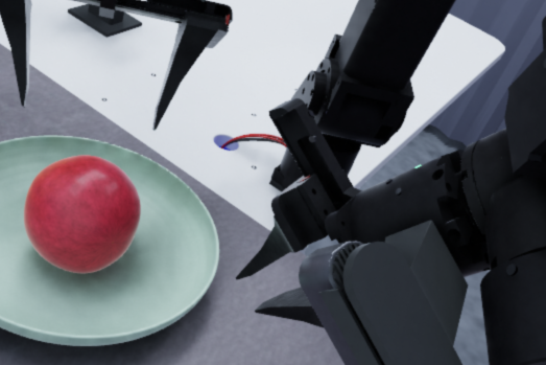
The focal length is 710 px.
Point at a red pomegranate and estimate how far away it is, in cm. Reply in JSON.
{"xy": [60, 215], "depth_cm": 44.1}
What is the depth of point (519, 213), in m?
0.27
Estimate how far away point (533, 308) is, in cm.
25.5
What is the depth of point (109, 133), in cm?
63.5
